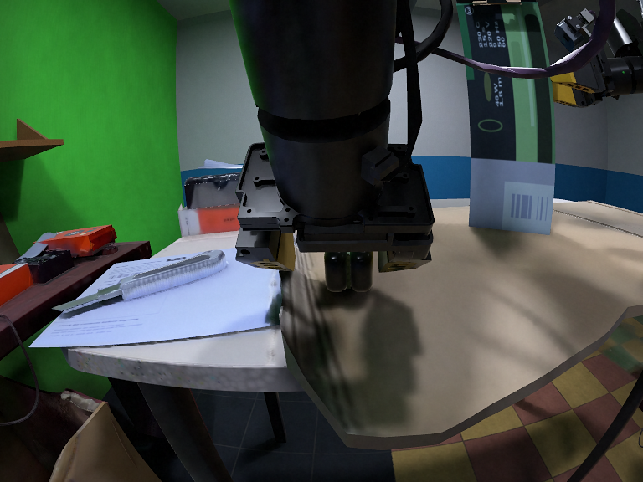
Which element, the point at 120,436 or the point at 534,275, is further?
the point at 120,436

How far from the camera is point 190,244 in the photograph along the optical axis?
0.43m

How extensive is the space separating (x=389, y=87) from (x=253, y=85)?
0.05 m

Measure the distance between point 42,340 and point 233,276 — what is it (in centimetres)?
19.9

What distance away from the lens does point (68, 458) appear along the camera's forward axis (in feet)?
0.76

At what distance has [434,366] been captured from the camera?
5.25 inches

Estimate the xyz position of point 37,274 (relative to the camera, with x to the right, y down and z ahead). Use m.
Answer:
(-0.521, 0.062, 0.365)

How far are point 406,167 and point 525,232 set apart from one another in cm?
31.3

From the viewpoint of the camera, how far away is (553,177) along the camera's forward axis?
31.3 cm

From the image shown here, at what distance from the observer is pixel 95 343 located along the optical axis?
6.53 inches

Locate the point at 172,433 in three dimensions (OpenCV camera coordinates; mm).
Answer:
(-156, 202, 237)

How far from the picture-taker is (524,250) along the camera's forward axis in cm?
28.5

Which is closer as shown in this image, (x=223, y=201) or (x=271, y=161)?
(x=271, y=161)

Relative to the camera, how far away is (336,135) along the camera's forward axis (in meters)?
0.10

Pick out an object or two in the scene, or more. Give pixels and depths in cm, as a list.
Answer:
- orange box (76, 241): 47.1 cm
- utility knife (148, 284): 24.8 cm
- black tray (54, 264): 40.2 cm

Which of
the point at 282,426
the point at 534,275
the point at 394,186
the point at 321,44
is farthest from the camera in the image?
the point at 282,426

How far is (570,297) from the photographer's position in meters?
0.17

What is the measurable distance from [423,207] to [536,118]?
0.33 meters
